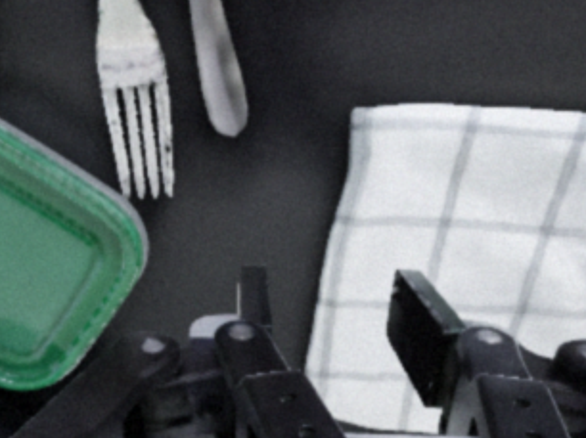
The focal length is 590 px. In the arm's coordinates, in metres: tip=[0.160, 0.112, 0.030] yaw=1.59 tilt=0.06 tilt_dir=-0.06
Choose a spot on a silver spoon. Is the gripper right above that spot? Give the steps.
Silver spoon: at (209, 20)
Spot straight below the gripper: (301, 217)
Offset right in the image ≈ -0.036 m
Offset up in the image ≈ 0.069 m
Image right, in the arm's axes = (cos(yaw), sin(yaw)) = (cos(1.59), sin(1.59)) = (-0.019, 1.000)
Image up, in the arm's axes = (-sin(yaw), cos(yaw)) = (-1.000, -0.019)
Move = offset right · image right + offset up · image up = -0.036 · (-0.019, 1.000) + 0.069 · (-1.000, -0.019) = (-0.068, -0.037) m
New position = tip + move = (0.160, 0.112) + (-0.068, -0.037) = (0.092, 0.075) m
Distance to move = √((-0.068)² + (-0.037)²) = 0.077 m
Lined up (within 0.02 m)? 0.077 ≥ 0.02, so no
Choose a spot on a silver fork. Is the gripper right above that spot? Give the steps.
Silver fork: at (121, 33)
Spot straight below the gripper: (301, 217)
Offset right in the image ≈ -0.065 m
Offset up in the image ≈ 0.063 m
Image right, in the arm's axes = (cos(yaw), sin(yaw)) = (cos(1.59), sin(1.59)) = (-0.019, 1.000)
Image up, in the arm's axes = (-sin(yaw), cos(yaw)) = (-1.000, -0.019)
Move = offset right · image right + offset up · image up = -0.065 · (-0.019, 1.000) + 0.063 · (-1.000, -0.019) = (-0.062, -0.066) m
New position = tip + move = (0.160, 0.112) + (-0.062, -0.066) = (0.098, 0.046) m
Distance to move = √((-0.062)² + (-0.066)²) = 0.091 m
Lined up (within 0.02 m)? 0.091 ≥ 0.02, so no
